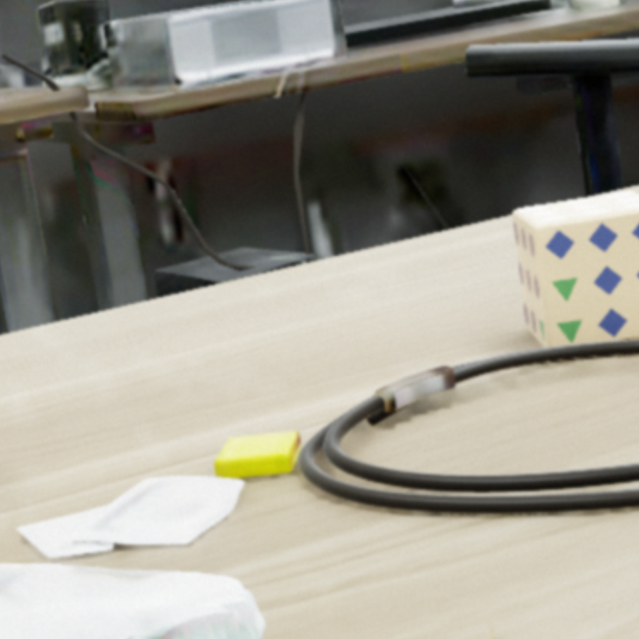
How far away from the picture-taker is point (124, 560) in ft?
2.042

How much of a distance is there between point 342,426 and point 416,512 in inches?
3.60

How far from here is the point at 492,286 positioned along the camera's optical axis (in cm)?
100.1

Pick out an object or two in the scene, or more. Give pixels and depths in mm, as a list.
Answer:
- patterned cube (617,253): 819 mm

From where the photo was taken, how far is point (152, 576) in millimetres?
452

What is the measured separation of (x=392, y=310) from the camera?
3.206 ft

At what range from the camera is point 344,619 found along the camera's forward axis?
0.537 metres

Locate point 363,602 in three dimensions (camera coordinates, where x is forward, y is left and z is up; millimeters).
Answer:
(549, -13, -82)

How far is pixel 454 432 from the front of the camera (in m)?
0.722

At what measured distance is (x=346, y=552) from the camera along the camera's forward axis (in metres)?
0.597

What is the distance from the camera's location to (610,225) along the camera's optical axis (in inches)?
32.16

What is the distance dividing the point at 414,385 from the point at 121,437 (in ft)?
0.423

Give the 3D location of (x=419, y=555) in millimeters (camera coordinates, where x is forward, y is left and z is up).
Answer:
(583, -31, -72)

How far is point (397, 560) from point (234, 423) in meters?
0.216
